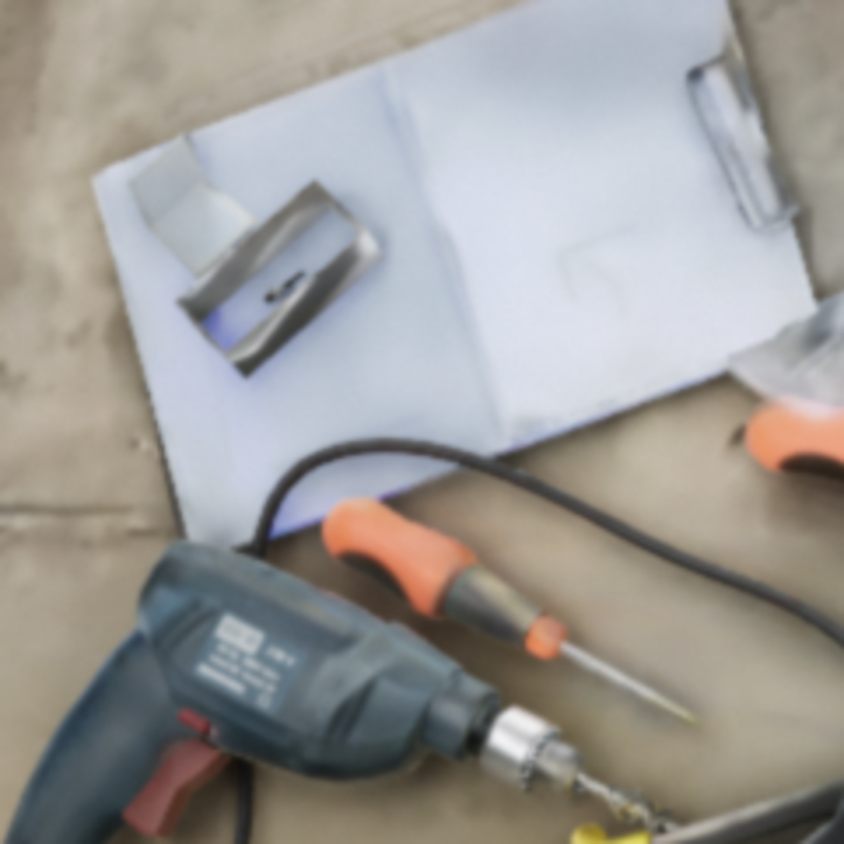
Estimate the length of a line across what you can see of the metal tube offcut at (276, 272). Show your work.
Real size ≈ 4.8 cm
Edges: (246, 238), (316, 318)
Size in the image = √((316 - 246)² + (318 - 238)²) = 106 px
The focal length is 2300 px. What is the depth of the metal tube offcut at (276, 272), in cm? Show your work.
Depth = focal length · real size / size in the image = 2300 · 4.8 / 106 = 104.2 cm
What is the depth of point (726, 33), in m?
1.07
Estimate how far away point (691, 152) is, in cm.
104.5
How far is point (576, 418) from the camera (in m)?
1.00
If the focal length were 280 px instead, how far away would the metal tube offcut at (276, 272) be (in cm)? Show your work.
Depth = focal length · real size / size in the image = 280 · 4.8 / 106 = 12.7 cm
